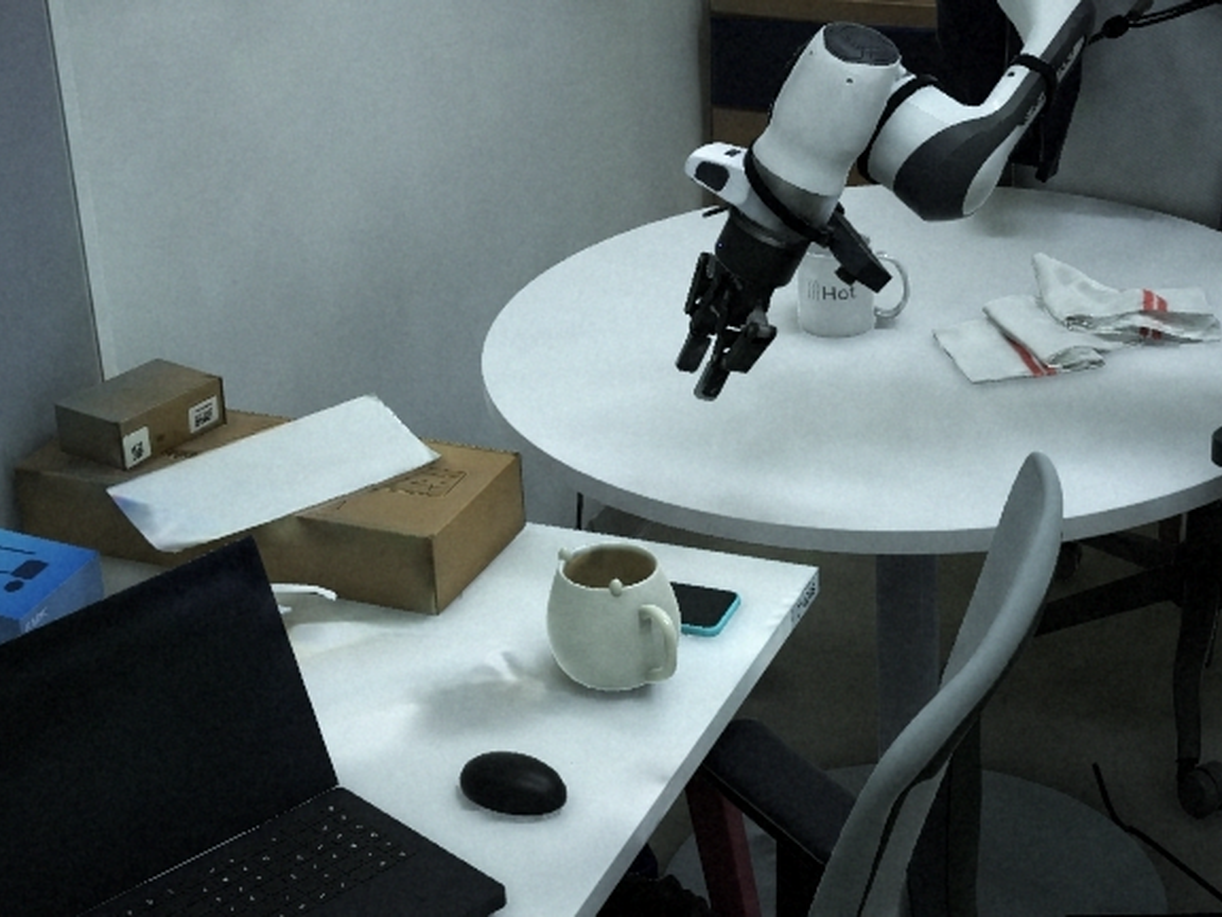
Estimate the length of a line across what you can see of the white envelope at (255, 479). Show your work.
True size ≈ 27.9 cm
Endpoints: (132, 524), (406, 426)
Size in the image = √((406 - 132)² + (524 - 426)²) = 291 px
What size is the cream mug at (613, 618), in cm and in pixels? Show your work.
True size ≈ 12.9 cm
Endpoints: (613, 541), (613, 689)
Size in the image = 689 - 541 = 148 px
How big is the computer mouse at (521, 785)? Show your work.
True size ≈ 9.0 cm
Endpoints: (460, 770), (568, 797)
Size in the image = √((568 - 460)² + (797 - 770)²) = 111 px
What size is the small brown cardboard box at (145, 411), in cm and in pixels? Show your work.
True size ≈ 16.7 cm
Endpoints: (60, 449), (222, 378)
Size in the image = √((222 - 60)² + (449 - 378)²) = 177 px
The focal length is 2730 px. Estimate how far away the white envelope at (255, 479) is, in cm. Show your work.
Depth = focal length × true size / size in the image = 2730 × 27.9 / 291 = 261.7 cm
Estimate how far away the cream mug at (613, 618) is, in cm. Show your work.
Depth = focal length × true size / size in the image = 2730 × 12.9 / 148 = 238.0 cm
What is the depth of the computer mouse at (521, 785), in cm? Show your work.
Depth = focal length × true size / size in the image = 2730 × 9.0 / 111 = 221.4 cm
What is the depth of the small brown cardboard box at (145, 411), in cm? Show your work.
Depth = focal length × true size / size in the image = 2730 × 16.7 / 177 = 257.6 cm
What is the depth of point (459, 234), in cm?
347.8
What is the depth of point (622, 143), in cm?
391.6
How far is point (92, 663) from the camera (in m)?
2.05
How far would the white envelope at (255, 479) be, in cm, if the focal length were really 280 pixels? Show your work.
Depth = focal length × true size / size in the image = 280 × 27.9 / 291 = 26.8 cm
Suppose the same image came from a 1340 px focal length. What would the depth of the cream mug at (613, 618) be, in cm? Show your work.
Depth = focal length × true size / size in the image = 1340 × 12.9 / 148 = 116.8 cm
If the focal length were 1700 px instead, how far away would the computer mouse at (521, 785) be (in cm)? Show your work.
Depth = focal length × true size / size in the image = 1700 × 9.0 / 111 = 137.8 cm
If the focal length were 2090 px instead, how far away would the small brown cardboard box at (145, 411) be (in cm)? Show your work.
Depth = focal length × true size / size in the image = 2090 × 16.7 / 177 = 197.2 cm
